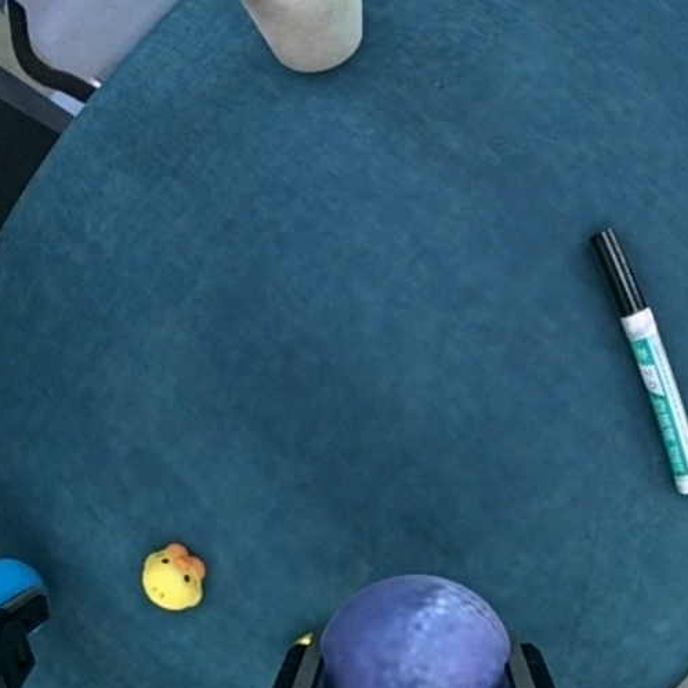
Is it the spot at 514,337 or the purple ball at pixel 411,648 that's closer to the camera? purple ball at pixel 411,648
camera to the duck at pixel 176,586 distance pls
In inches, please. 9.1
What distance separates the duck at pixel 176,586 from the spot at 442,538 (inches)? 5.7
